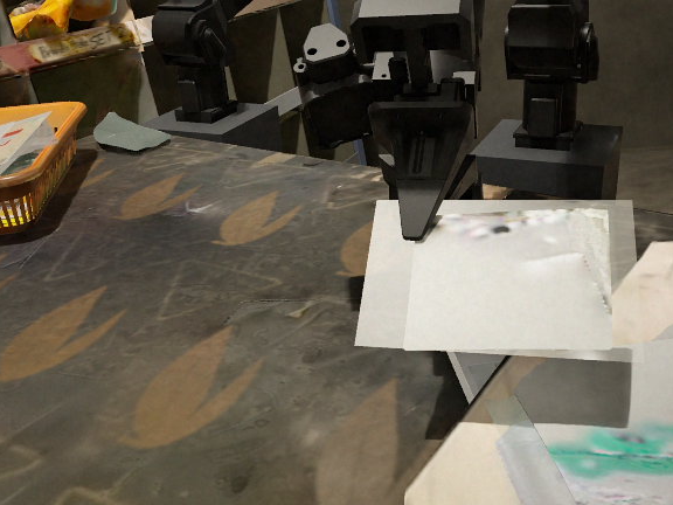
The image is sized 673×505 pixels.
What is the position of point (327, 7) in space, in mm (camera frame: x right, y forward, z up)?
(-20, 1748, 573)

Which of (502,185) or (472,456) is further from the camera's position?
(502,185)

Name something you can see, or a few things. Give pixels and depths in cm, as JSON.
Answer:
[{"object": "grey green rag", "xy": [129, 138], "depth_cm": 89.0}]

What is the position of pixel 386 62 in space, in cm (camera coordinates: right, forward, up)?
(3.0, 44.9, 11.4)

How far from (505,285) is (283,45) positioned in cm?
129.0

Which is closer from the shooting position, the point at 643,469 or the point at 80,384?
the point at 643,469

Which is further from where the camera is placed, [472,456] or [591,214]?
[591,214]

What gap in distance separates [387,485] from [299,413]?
0.076 m

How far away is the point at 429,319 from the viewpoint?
15.00 inches

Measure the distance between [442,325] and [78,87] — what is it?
1.048 m

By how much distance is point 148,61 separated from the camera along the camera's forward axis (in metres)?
1.452

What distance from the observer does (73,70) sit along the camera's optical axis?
1.246 m

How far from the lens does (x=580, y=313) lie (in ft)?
1.202

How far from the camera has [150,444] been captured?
0.407m

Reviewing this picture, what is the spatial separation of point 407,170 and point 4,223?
0.435m

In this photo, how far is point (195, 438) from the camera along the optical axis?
1.340 ft

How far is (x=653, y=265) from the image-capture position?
20.57 inches

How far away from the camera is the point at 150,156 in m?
0.872
